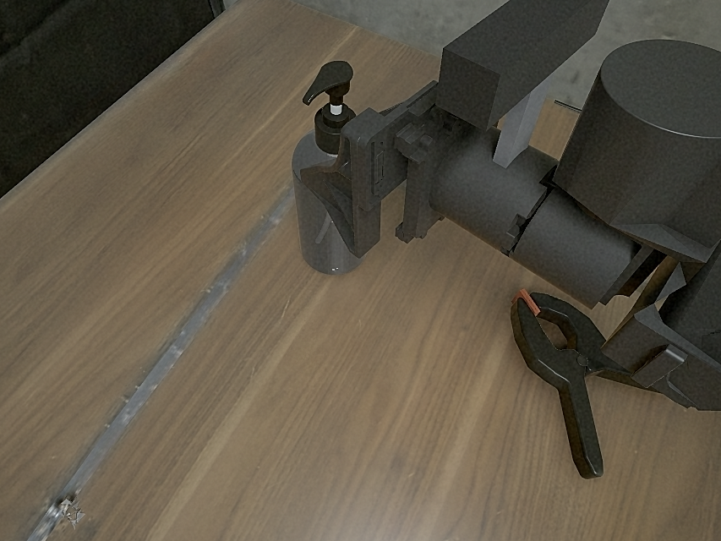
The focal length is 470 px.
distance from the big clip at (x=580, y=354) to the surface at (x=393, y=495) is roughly 7.9 inches
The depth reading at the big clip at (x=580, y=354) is 16.3 inches.
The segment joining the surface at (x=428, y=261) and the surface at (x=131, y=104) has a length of 15.9 inches.
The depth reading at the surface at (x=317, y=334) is 17.0 inches.
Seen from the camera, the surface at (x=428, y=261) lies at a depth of 18.8 inches.
